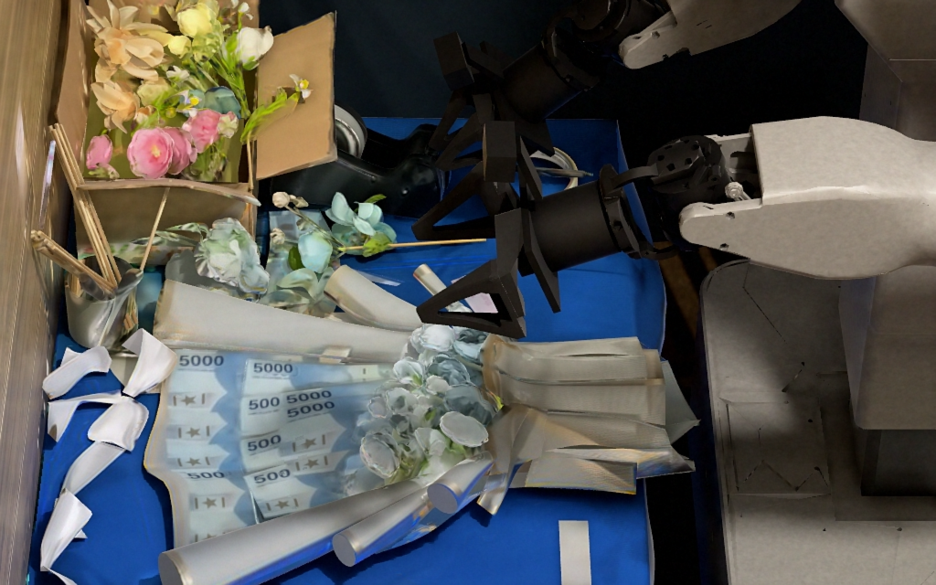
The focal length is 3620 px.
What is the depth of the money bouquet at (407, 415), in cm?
318.7
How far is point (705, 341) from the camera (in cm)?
333.1
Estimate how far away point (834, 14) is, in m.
3.628
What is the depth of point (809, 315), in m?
3.357
